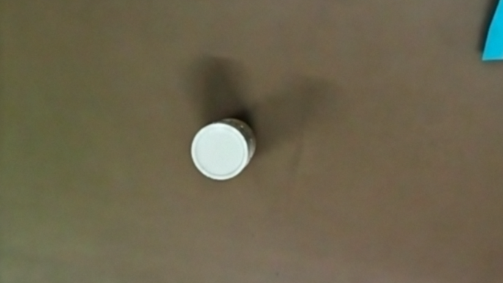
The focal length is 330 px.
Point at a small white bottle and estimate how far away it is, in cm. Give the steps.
Pixel: (216, 145)
Edge pixels: (203, 127), (244, 167)
Size in pixels = √((244 − 203)² + (167 − 127)²) = 57 px
Real size ≈ 3.2 cm
Distance = focal length × real size ÷ size in pixels = 330 × 3.2 ÷ 57 = 18.5 cm
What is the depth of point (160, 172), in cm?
24.2
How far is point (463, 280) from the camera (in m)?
0.258
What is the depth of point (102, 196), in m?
0.246
